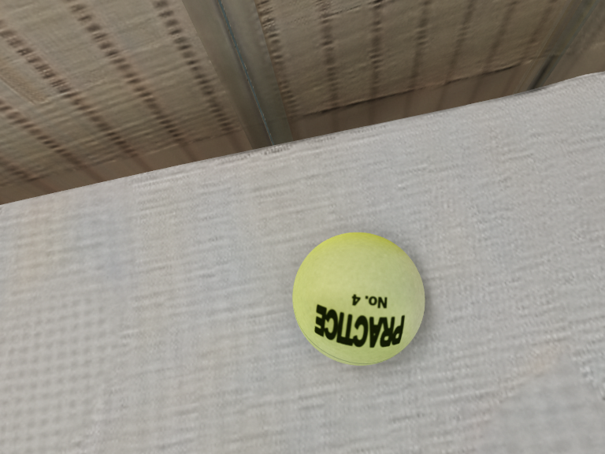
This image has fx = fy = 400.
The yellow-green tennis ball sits 17.1 centimeters from the camera.
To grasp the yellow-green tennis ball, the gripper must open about 6.1 centimeters.
